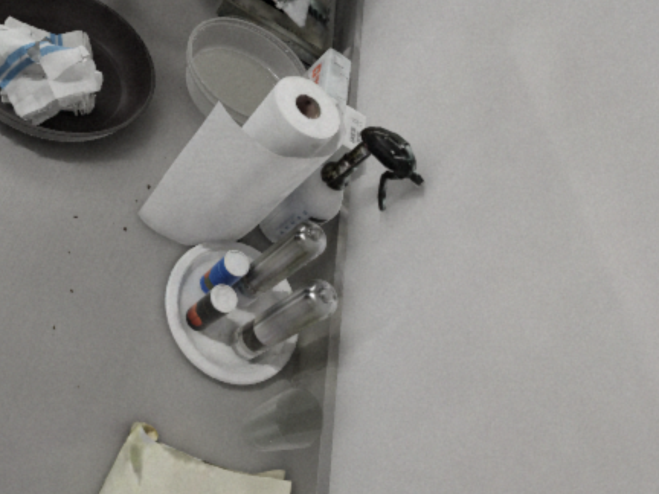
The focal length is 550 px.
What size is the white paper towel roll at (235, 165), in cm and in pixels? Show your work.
Real size ≈ 32.9 cm
Opposite edges: (161, 234), (319, 87)
Size in the image = √((319 - 161)² + (234 - 87)²) = 216 px
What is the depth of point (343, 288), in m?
0.86
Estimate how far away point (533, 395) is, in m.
0.49
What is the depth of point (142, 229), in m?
0.85
